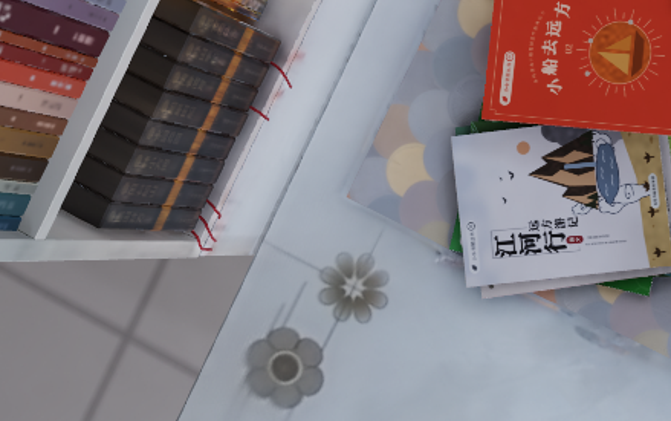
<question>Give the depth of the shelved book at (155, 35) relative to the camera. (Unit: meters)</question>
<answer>1.4</answer>
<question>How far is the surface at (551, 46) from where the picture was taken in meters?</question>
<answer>1.6</answer>
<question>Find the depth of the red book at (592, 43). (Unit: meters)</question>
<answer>1.6</answer>
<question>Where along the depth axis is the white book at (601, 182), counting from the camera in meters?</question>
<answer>1.6</answer>
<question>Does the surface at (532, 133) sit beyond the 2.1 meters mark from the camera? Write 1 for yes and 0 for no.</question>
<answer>0</answer>
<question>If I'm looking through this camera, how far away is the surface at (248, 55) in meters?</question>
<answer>1.5</answer>
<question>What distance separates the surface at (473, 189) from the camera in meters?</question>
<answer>1.7</answer>
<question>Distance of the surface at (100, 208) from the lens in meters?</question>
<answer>1.4</answer>
